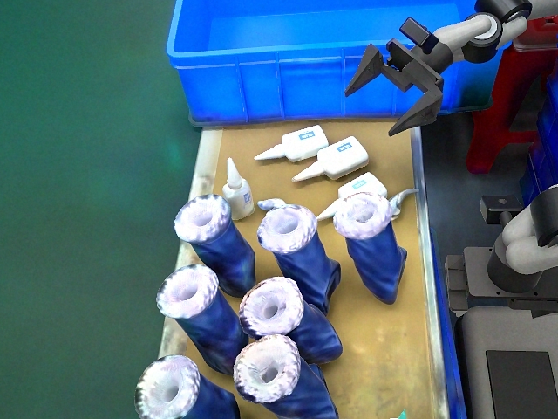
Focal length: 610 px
Find the distance between the white glue bottle seen at (343, 161) and the camera.
From where the picture was taken, the white glue bottle seen at (343, 161) is about 1.088 meters away.
I'd like to know which is nearer the camera: the point at (444, 62) or the point at (287, 370).
Out of the point at (444, 62) and the point at (287, 370), closest to the camera is the point at (287, 370).
In this image, is the point at (338, 211) over 0.7 meters away from the camera?
Yes.
closer one? the point at (216, 285) / the point at (547, 138)
In this photo, of the point at (216, 285) and the point at (547, 138), the one closer to the camera is the point at (216, 285).
Say the depth of the point at (408, 337).
From where the picture was taken, the point at (408, 337) is about 0.917 meters away.
What's the 3D distance the point at (338, 211) to the white glue bottle seen at (343, 161)?
The white glue bottle seen at (343, 161) lies at a distance from the point at (338, 211) of about 0.229 meters.
